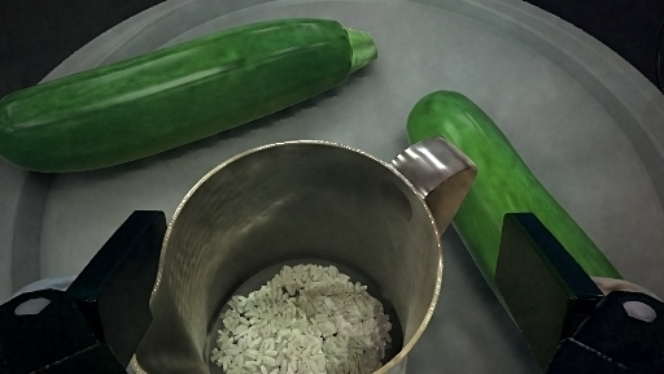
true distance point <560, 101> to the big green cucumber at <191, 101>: 19.9 cm
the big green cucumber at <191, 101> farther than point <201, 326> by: 5.0 cm
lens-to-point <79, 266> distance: 20.2 cm
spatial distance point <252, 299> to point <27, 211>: 11.2 cm
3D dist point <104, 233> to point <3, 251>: 3.8 cm
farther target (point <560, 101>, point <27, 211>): point <560, 101>
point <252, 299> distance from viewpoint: 18.5 cm
